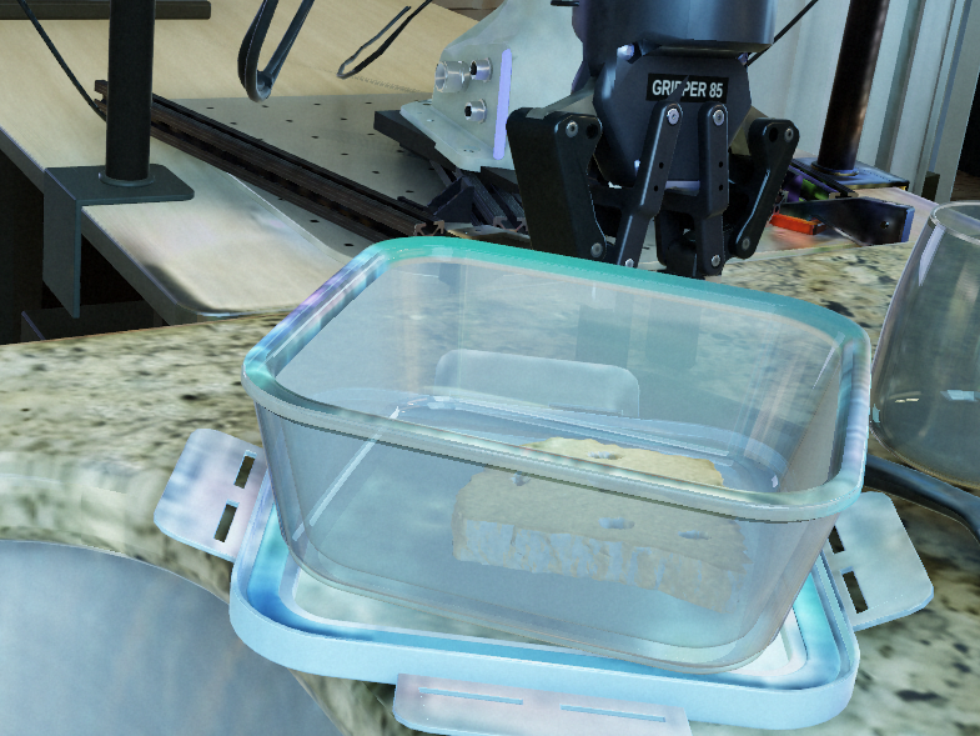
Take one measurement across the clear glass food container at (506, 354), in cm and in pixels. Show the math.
Physical size: about 15.2 cm
Edge pixels: (247, 394), (851, 506)
Apparent size = sqrt((851 - 247)^2 + (506 - 394)^2) = 614 px
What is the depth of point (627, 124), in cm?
56.7
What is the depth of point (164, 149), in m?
1.184
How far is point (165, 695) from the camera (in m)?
0.550
